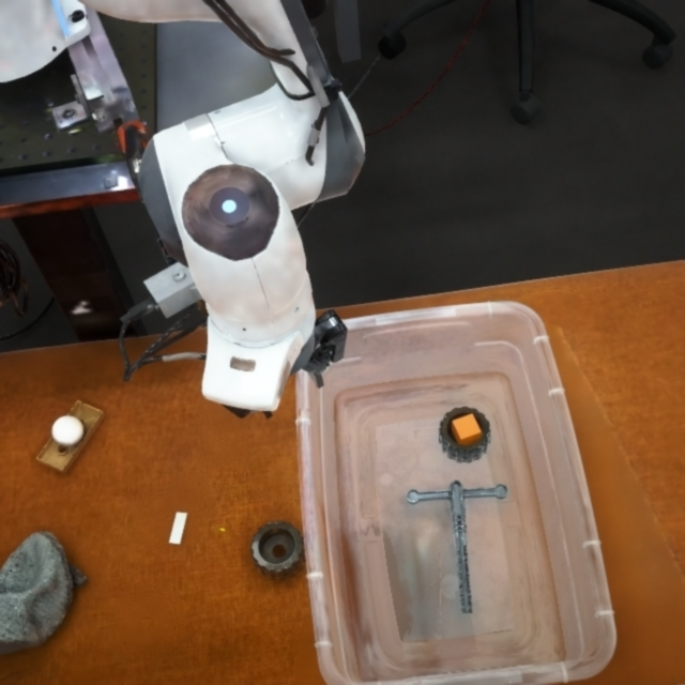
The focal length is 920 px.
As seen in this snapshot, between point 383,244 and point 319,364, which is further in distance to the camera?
point 383,244

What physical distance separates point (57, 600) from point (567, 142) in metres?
1.413

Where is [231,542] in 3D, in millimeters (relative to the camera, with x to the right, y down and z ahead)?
(-126, 227, 1049)

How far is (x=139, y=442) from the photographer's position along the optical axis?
1121mm

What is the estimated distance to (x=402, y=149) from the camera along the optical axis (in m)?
1.969

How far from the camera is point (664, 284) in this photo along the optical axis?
3.961ft

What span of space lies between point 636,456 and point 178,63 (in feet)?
2.261

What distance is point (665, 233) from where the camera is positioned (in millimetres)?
1793

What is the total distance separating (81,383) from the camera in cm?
117.9

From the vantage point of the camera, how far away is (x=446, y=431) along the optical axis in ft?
3.469

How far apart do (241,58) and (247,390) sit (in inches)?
18.27

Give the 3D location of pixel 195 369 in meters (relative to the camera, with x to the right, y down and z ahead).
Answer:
(-0.187, 0.035, 1.177)

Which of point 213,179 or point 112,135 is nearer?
point 213,179

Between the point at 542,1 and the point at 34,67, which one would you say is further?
the point at 542,1

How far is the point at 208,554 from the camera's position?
1.043 m

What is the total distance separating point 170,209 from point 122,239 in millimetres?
1234

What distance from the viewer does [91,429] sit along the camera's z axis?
3.689 feet
